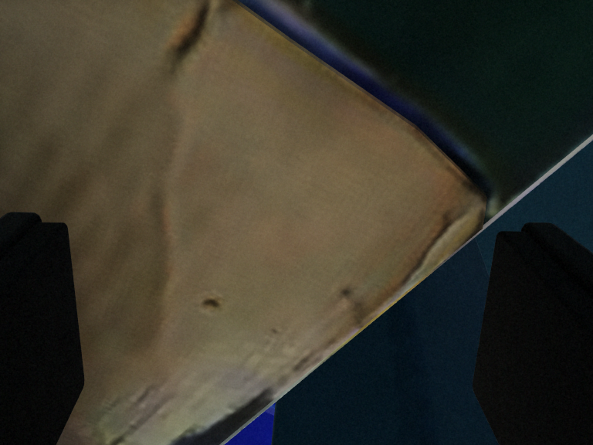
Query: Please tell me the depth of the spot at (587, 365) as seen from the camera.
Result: 2.0 inches.
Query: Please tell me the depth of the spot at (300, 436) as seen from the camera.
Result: 15.7 inches.
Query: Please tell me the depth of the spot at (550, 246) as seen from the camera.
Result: 2.6 inches.
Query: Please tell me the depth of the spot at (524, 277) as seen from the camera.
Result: 2.5 inches.
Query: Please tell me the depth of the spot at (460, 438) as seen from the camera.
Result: 13.0 inches.
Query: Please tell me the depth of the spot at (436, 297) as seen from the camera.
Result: 17.4 inches.
